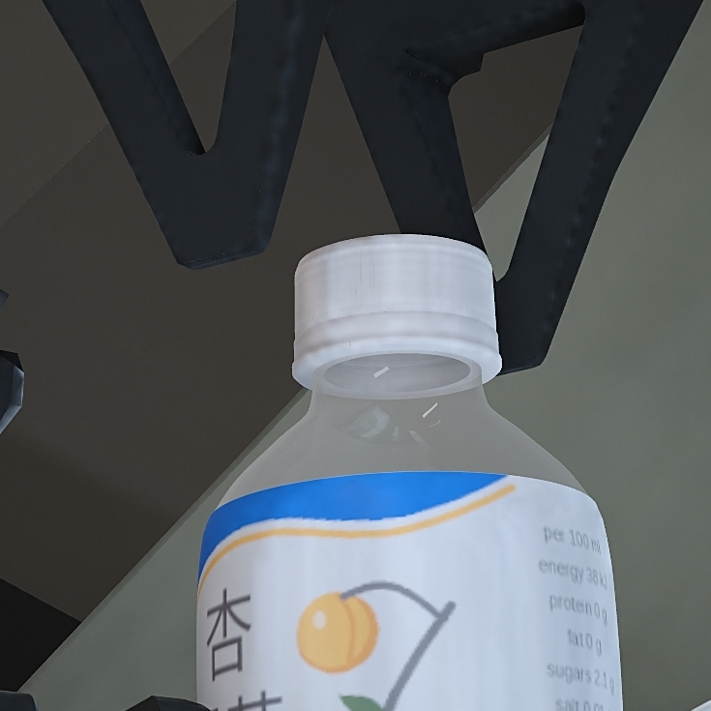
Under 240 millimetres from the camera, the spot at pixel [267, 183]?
no
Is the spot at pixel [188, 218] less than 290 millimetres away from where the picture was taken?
no
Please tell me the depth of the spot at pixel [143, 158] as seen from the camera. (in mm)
The distance from the camera to the spot at pixel [143, 158] comes out to 521 millimetres.
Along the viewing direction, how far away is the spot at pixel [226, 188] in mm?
The estimated depth of the spot at pixel [226, 188] from the camera is 513 millimetres.
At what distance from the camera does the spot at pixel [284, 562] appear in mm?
The spot at pixel [284, 562] appears at a camera distance of 513 millimetres.
